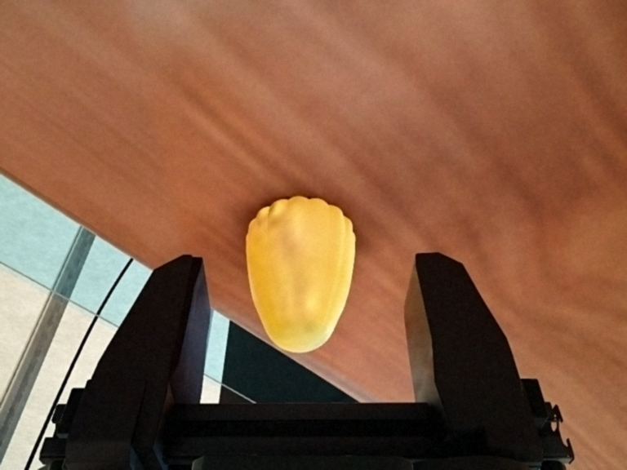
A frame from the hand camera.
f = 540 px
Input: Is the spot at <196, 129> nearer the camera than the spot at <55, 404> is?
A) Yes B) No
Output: A
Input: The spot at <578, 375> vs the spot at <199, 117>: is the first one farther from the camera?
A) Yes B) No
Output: A
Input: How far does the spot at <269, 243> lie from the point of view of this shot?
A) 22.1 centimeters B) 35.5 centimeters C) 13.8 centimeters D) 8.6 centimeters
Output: C
